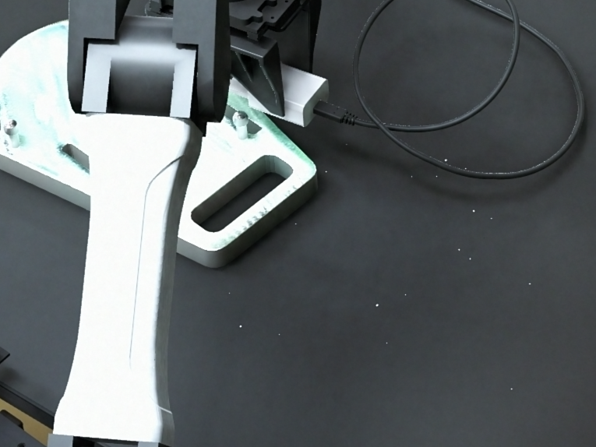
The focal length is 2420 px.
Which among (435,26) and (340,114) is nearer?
(340,114)

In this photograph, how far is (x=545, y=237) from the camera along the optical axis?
1781 millimetres

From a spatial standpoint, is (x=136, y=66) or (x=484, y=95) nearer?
(x=136, y=66)

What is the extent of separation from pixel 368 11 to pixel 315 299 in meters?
0.305

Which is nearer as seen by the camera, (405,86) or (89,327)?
(89,327)

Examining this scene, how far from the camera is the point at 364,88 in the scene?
1894 millimetres

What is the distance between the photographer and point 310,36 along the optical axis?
1.782 metres

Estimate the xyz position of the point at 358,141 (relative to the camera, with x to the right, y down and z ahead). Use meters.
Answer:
(0.047, -0.063, 1.856)

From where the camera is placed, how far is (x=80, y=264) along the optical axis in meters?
1.788

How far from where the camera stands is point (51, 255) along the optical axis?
1796 millimetres

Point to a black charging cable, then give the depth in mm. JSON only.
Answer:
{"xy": [344, 114], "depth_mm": 1785}

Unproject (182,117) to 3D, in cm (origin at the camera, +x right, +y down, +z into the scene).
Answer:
(-6.9, -6.3, 143.7)

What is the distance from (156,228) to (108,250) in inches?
1.22

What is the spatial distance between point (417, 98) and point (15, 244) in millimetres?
334

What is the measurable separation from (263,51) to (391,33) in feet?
0.764

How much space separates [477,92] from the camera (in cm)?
188.5

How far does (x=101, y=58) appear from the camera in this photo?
57.05 inches

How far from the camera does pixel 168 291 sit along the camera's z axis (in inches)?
57.50
